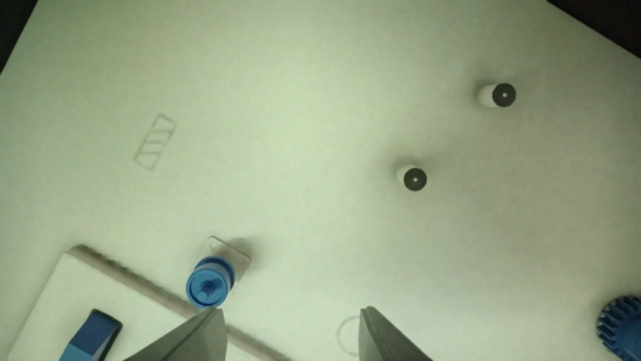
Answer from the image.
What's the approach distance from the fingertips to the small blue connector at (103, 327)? 48 millimeters
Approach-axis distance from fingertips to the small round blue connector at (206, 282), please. 50 millimeters
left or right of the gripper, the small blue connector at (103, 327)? left
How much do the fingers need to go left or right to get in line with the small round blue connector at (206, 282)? left by 31 millimeters
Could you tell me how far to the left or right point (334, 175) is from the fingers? right by 11 millimeters
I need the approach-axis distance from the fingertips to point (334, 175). 88 millimeters
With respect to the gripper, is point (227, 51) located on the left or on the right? left
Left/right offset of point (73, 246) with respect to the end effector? left by 84 millimeters
